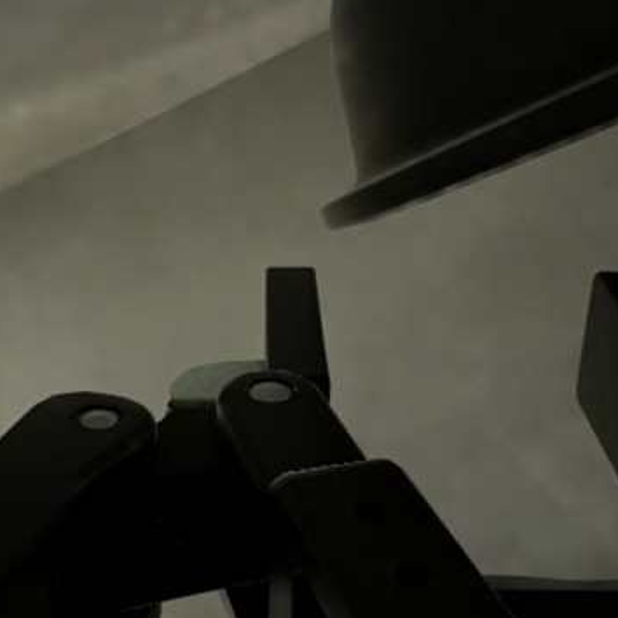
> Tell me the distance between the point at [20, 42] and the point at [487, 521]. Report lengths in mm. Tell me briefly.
219 millimetres or so.
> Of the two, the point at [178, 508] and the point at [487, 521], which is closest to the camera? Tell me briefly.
I'd say the point at [178, 508].
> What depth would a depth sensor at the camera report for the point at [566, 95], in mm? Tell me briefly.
Close to 121 millimetres.
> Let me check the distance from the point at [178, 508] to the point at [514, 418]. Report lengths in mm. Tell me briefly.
Close to 246 millimetres.
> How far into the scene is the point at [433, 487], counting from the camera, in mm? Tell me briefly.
365 millimetres from the camera.
